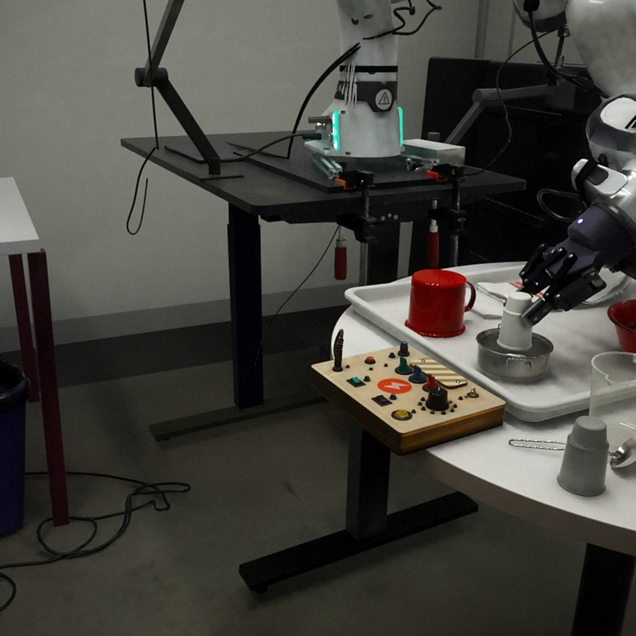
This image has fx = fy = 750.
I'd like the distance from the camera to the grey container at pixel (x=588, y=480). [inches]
28.4
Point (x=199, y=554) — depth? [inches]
69.1
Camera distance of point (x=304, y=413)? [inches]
95.2
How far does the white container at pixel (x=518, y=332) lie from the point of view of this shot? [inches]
37.8
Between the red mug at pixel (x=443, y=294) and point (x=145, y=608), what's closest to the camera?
red mug at pixel (x=443, y=294)
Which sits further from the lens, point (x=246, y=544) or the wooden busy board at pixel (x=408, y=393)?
point (x=246, y=544)
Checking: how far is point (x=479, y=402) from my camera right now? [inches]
33.3
